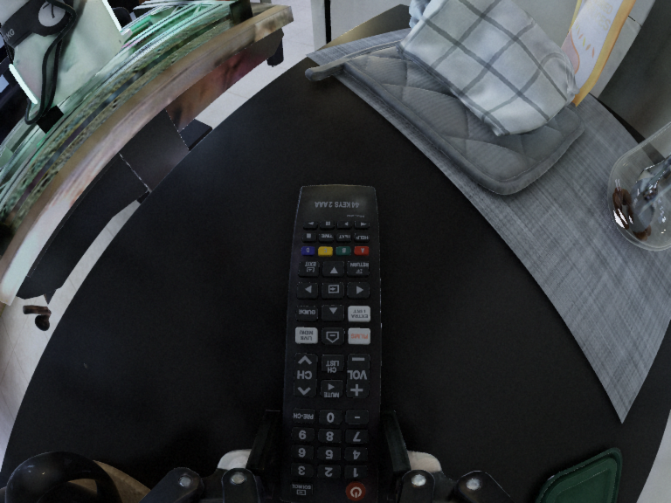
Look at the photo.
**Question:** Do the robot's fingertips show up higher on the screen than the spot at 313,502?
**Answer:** Yes.

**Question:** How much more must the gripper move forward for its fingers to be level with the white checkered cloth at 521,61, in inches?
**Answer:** 3.6in.

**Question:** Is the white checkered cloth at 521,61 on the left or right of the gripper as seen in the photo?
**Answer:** Right.

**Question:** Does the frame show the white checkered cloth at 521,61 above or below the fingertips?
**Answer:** Above.

